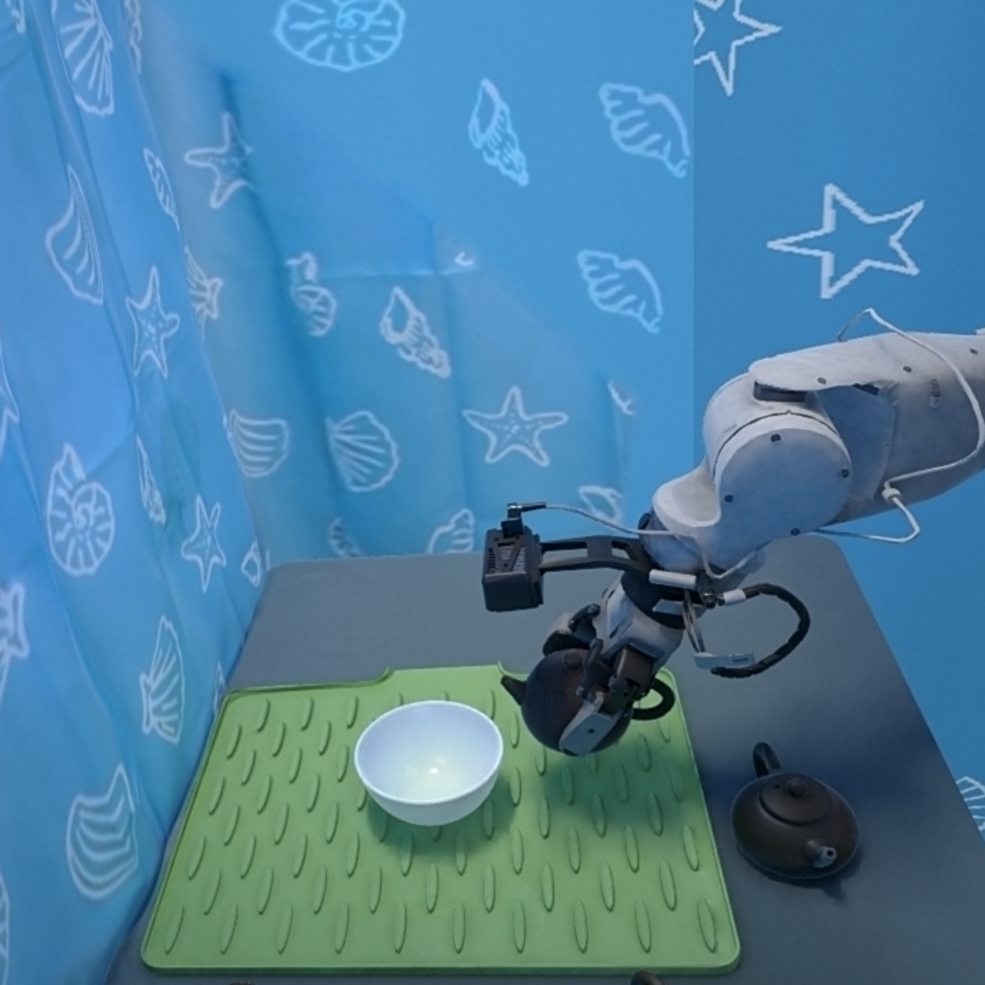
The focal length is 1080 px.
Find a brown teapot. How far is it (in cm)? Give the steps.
Location: (550, 720)
Edge pixels: (507, 674), (566, 725)
Size in the image = sqrt((566 - 507)^2 + (725 - 674)^2) = 78 px
Actual size: about 5.9 cm
Distance = focal length * actual size / size in the image = 1080 * 5.9 / 78 = 81.7 cm
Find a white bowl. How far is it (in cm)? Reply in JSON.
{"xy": [457, 766], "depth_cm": 85.4}
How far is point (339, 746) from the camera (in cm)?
91.9
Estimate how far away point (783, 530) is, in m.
0.65
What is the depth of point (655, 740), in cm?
86.9
